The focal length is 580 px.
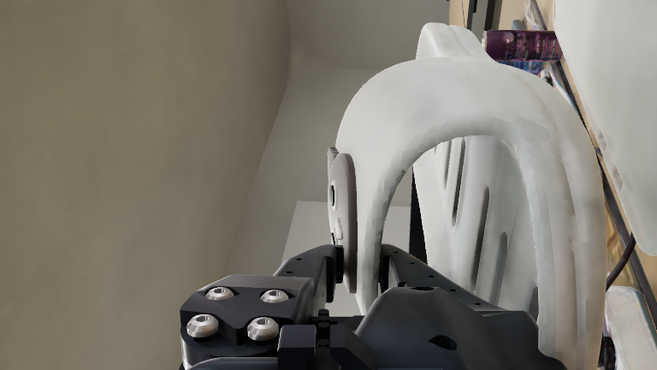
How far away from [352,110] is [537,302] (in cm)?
8.7

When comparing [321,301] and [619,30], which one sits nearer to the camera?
[321,301]

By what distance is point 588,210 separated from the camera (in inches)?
4.20

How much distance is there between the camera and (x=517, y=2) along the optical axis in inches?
57.12

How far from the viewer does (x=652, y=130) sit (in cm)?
21.3

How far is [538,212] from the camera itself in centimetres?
10.6

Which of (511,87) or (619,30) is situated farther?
(619,30)

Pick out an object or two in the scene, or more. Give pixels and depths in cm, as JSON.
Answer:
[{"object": "slipper", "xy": [504, 238], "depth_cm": 15.6}]

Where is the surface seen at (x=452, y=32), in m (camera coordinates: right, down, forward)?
(0.059, -0.072, 0.276)

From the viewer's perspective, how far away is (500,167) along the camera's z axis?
0.162 metres

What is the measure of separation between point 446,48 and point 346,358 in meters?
0.189

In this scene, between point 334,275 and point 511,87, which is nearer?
point 511,87

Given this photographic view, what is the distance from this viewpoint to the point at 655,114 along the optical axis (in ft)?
0.693

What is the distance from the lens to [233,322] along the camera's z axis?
9.4cm

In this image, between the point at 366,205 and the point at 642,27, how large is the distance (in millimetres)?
151

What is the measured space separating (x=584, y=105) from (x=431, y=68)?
6.69 inches

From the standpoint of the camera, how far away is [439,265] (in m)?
0.242

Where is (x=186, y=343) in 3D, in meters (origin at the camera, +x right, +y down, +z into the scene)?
(-0.023, 0.025, 0.093)
